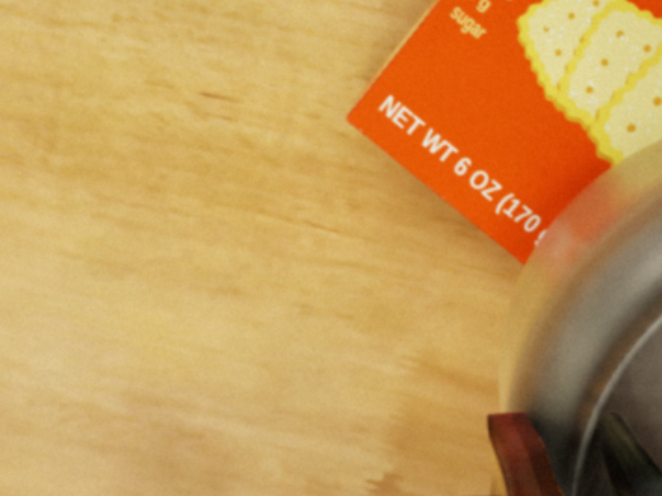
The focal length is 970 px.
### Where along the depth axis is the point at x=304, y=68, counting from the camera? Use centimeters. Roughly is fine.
31

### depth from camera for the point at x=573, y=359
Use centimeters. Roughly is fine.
16

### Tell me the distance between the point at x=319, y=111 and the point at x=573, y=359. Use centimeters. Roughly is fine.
17

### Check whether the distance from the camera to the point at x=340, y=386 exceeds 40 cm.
Nope.

